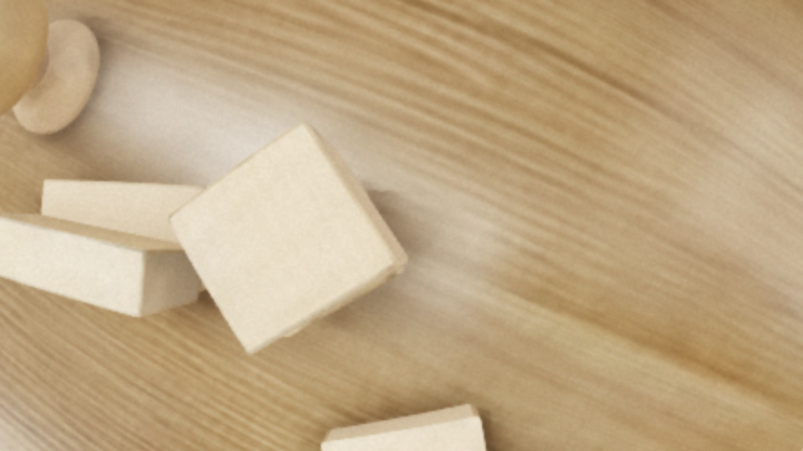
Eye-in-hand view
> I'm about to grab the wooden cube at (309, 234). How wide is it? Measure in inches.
I'd estimate 1.3 in.
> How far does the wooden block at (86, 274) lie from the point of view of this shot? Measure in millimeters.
The wooden block at (86, 274) sits about 98 mm away.
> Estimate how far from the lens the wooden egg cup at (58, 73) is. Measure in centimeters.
12.9 cm.
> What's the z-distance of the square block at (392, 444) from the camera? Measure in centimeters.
Roughly 13.1 cm from the viewpoint.
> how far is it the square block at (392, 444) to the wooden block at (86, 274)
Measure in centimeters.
Approximately 9.0 cm.
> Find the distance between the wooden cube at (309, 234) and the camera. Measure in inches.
Close to 3.2 in.
